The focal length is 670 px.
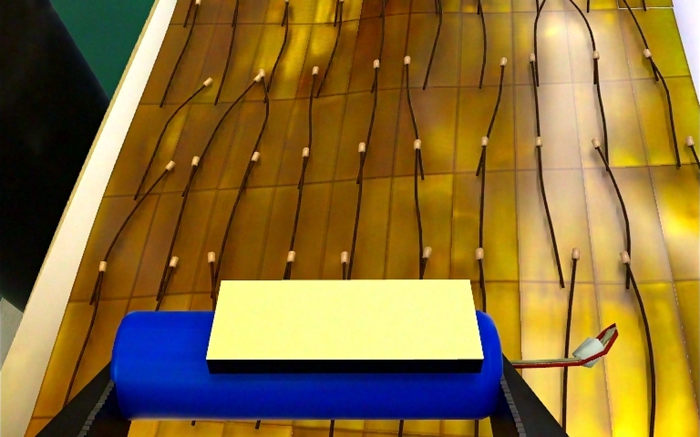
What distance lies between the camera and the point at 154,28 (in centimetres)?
32.7

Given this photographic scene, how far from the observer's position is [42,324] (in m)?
0.25

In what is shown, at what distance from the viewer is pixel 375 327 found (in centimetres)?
11.2

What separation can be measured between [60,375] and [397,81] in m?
0.17

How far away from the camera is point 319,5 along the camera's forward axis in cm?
32.1

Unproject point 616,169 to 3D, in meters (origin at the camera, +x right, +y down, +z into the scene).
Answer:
(0.096, -0.018, 0.242)

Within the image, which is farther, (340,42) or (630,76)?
(340,42)

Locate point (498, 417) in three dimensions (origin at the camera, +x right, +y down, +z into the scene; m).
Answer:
(0.025, 0.034, 0.114)

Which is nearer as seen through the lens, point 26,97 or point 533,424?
point 533,424

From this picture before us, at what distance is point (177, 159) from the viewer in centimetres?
28.0

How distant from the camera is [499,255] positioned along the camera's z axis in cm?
22.5

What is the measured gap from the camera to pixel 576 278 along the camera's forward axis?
21.7 centimetres

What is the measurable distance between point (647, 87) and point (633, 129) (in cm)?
2.4

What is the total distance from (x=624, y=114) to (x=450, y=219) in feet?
0.27

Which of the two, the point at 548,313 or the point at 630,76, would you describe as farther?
the point at 630,76

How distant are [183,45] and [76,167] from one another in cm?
9.4

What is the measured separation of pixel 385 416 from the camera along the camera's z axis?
0.12m
